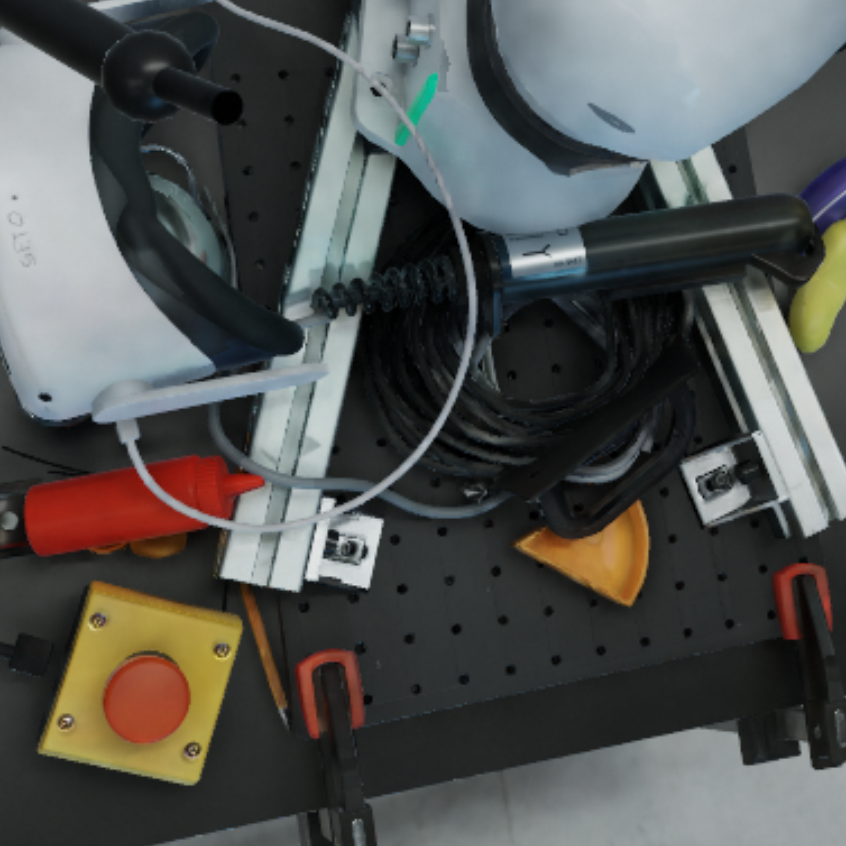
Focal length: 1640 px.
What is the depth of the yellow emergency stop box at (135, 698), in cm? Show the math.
Actual span: about 7.8 cm
Endpoints: (118, 769), (161, 597)
Span in pixels = sqrt((161 - 118)^2 + (769 - 597)^2) = 177 px
Depth = focal length * actual span / span in pixels = 1640 * 7.8 / 177 = 72.3 cm
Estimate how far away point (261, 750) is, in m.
0.822
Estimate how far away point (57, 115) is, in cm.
71.5
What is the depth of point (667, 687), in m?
0.899
